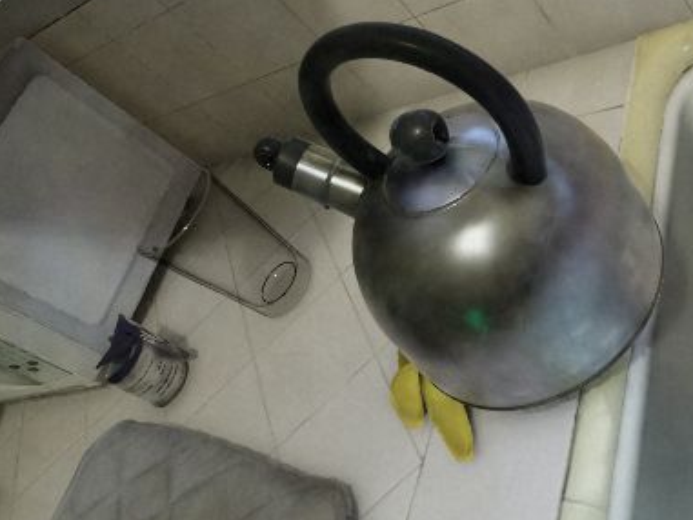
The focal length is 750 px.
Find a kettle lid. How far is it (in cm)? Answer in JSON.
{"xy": [446, 171], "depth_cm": 42.1}
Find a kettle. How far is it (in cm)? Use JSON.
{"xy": [577, 280], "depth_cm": 40.8}
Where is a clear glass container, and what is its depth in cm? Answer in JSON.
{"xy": [191, 231], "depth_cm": 59.7}
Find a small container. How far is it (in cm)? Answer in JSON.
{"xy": [142, 360], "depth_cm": 69.1}
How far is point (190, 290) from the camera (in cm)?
82.1
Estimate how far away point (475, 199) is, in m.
0.409
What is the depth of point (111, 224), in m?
0.825
